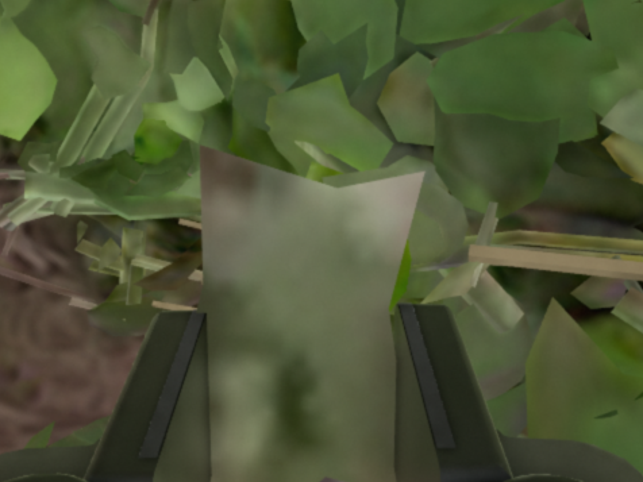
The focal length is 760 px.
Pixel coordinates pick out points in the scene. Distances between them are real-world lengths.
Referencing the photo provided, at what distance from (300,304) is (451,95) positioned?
0.107 m

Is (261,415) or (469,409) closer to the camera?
(469,409)

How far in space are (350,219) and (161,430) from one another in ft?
0.116

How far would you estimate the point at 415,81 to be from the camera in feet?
0.654

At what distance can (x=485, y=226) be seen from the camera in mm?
177

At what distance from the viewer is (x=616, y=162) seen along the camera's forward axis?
215 mm

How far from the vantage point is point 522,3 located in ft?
0.615

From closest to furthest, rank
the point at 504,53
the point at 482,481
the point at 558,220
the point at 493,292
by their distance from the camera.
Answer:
1. the point at 482,481
2. the point at 504,53
3. the point at 493,292
4. the point at 558,220

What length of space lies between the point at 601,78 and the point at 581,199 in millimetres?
57

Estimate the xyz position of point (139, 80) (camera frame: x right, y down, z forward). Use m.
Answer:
(-0.056, -0.050, 0.232)

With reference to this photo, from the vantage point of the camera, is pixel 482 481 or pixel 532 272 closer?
pixel 482 481

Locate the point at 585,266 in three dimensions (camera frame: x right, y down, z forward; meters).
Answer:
(0.058, 0.006, 0.166)

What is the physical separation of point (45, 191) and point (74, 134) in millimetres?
20

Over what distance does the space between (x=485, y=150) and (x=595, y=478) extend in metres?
0.125

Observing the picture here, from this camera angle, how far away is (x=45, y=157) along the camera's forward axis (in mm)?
237

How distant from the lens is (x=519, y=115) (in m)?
0.179

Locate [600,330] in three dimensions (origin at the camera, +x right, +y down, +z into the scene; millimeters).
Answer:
(83, 26, 225)

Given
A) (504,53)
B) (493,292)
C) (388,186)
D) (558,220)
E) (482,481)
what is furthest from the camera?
(558,220)

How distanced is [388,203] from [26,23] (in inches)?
7.35

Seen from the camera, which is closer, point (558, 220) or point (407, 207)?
point (407, 207)

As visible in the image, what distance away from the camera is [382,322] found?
9.5 centimetres

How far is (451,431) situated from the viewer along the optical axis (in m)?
0.068

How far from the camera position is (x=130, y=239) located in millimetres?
252
